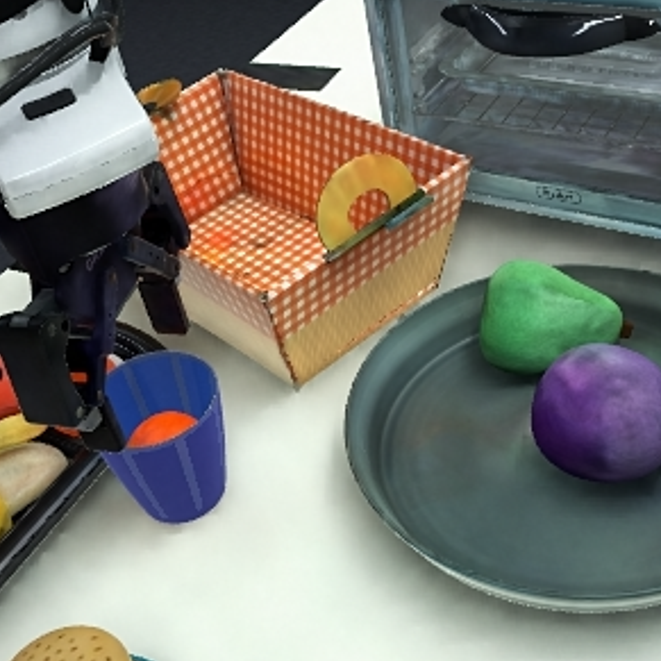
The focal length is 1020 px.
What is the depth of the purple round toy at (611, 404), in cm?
53.6
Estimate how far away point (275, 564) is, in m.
0.56
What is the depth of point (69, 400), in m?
0.47
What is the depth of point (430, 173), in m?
0.69
